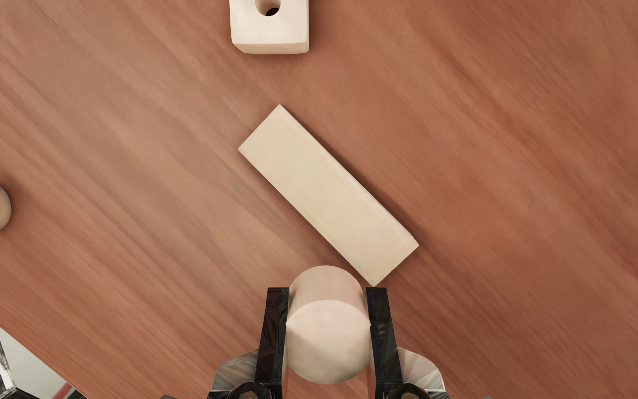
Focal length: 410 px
Kindly provide the distance between the short wooden cylinder at (338, 355) and the long wooden block at (324, 189).

3.2 inches

distance from camera to the long wooden block at (324, 189)?

7.5 inches

How far does the surface at (243, 364) sit from the surface at (313, 296)?

1.1 inches

Please verify whether the lens is less than 9 inches from the short wooden cylinder at (338, 355).

yep

I want to know how far the surface at (313, 296) is from the camera.

5.0 inches

what is distance of the surface at (284, 37) to the camera

6.3 inches

Say the depth of the surface at (325, 320).

4.9 inches

